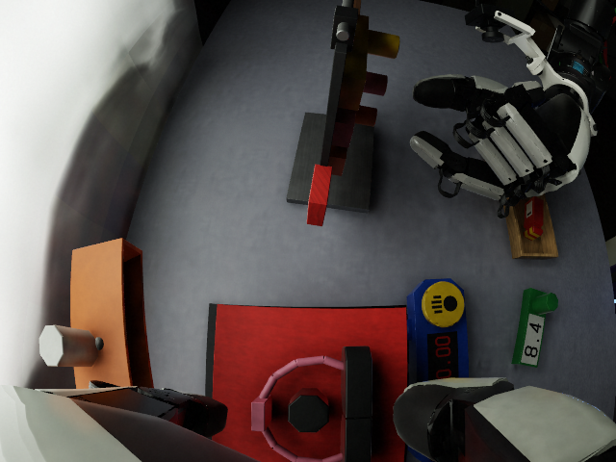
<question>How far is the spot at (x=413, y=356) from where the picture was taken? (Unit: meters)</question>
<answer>In this image, the depth of the spot at (x=413, y=356) is roughly 0.22 m.</answer>
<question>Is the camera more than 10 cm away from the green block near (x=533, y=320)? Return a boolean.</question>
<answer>true</answer>
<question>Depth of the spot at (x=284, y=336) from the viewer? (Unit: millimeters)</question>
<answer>Looking through the camera, the spot at (x=284, y=336) is about 148 mm away.</answer>
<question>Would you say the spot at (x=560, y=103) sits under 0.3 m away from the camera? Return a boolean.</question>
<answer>true</answer>
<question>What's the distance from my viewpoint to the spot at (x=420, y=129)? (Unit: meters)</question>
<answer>The distance between the lens and the spot at (x=420, y=129) is 0.32 m.</answer>
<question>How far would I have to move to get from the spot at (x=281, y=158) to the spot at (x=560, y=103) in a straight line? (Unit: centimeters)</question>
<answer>The real-world distance between the spot at (x=281, y=158) and the spot at (x=560, y=103) is approximately 27 cm.</answer>
